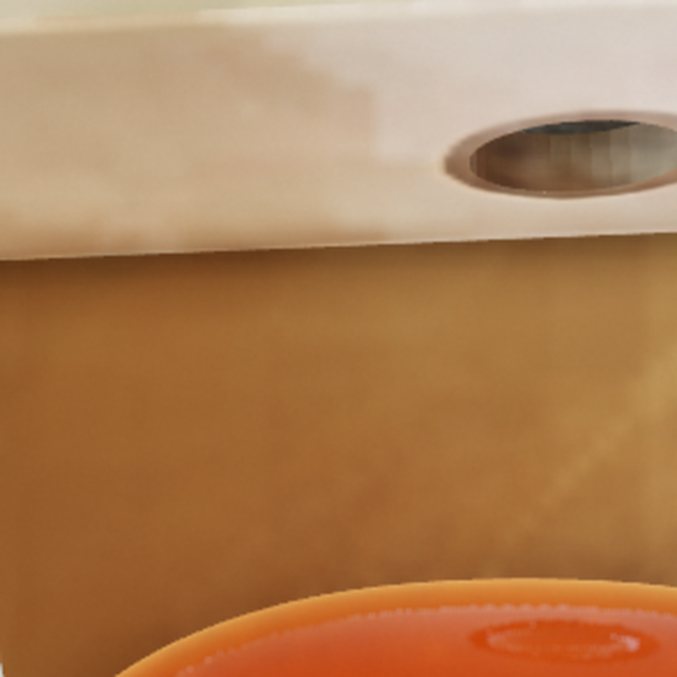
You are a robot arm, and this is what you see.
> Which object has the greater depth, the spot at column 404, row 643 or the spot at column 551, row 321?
the spot at column 551, row 321
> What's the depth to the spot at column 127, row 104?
approx. 10.2 centimeters
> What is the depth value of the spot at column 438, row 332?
approx. 14.1 centimeters
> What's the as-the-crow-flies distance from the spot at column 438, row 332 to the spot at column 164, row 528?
approx. 3.6 centimeters
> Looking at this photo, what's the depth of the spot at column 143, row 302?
approx. 14.5 centimeters
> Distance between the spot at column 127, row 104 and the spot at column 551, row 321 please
approx. 5.6 centimeters
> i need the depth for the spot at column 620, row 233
approx. 14.0 centimeters
